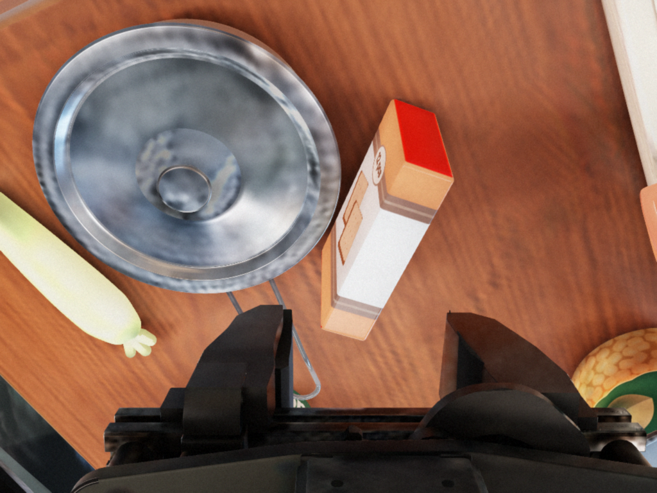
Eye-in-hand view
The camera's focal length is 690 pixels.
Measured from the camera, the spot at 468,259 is 29 centimetres away.
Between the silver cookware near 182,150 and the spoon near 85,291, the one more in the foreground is the silver cookware.
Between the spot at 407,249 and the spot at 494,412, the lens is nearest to the spot at 494,412.
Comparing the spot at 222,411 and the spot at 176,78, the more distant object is the spot at 176,78.
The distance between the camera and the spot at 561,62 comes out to 24 centimetres.
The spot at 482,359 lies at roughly 14 centimetres from the camera.
